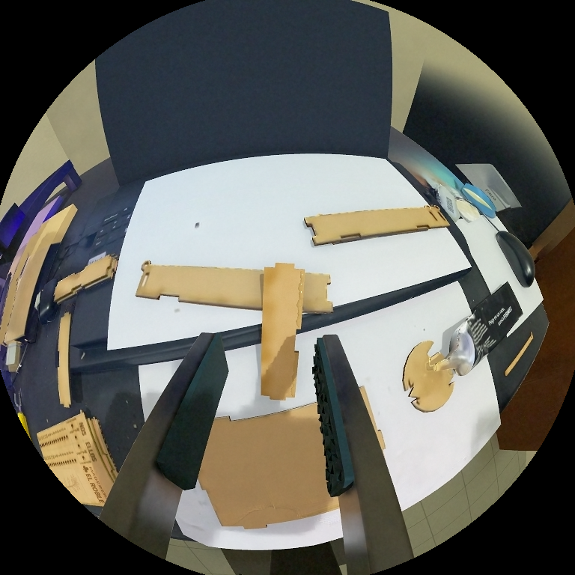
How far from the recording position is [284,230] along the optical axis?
0.459 ft

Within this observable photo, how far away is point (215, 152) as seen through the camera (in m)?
0.190

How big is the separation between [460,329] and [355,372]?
95 mm

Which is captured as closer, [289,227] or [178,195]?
[289,227]

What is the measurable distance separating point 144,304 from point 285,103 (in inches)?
9.20

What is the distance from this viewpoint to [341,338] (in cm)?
13.5

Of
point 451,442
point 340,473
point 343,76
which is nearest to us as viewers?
point 340,473

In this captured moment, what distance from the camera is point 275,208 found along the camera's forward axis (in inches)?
5.92

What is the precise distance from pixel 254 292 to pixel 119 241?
142 millimetres

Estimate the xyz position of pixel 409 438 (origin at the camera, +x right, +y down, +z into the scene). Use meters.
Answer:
(0.086, 0.106, 0.099)

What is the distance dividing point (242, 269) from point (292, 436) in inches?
4.22

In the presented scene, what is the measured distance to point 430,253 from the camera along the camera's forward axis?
5.34 inches

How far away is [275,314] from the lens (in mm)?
108

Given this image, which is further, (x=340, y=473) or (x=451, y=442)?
(x=451, y=442)

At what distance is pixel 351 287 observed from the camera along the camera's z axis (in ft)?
0.394

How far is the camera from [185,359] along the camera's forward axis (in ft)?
0.194

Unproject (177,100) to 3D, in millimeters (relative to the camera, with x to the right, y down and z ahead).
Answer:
(-120, -203, 134)
